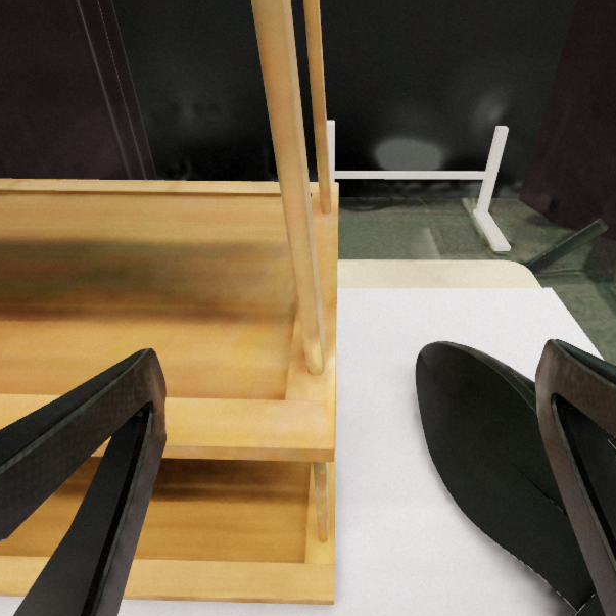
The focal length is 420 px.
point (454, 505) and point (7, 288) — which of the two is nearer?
point (7, 288)

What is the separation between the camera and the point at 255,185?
1.037ft

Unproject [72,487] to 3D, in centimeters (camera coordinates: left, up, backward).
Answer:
(18.2, -13.9, -34.5)

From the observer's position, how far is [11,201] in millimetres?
312

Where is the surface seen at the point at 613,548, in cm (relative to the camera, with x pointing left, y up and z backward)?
(-5.6, -4.4, -7.7)

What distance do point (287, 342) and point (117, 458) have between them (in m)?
0.110

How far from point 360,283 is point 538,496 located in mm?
350

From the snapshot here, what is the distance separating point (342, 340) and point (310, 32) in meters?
0.317

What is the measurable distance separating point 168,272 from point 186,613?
22.0cm

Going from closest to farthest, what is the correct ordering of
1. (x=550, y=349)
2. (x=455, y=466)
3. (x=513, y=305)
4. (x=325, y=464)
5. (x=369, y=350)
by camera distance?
(x=550, y=349), (x=325, y=464), (x=455, y=466), (x=369, y=350), (x=513, y=305)

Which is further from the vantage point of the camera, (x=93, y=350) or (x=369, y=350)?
(x=369, y=350)

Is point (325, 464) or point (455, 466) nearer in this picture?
point (325, 464)

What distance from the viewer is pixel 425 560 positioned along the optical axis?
0.301 m

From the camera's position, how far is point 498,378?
297mm

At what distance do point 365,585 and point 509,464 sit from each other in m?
0.127

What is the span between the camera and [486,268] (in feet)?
1.939

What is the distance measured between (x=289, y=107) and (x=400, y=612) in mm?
310

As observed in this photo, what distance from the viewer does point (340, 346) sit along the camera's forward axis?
1.504ft

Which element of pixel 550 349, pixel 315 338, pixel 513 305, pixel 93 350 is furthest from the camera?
pixel 513 305

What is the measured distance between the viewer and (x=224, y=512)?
326mm

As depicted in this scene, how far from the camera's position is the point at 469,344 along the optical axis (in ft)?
1.490

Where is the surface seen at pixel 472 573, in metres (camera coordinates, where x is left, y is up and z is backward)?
(-0.113, -0.181, -0.293)

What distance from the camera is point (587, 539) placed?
0.264 feet
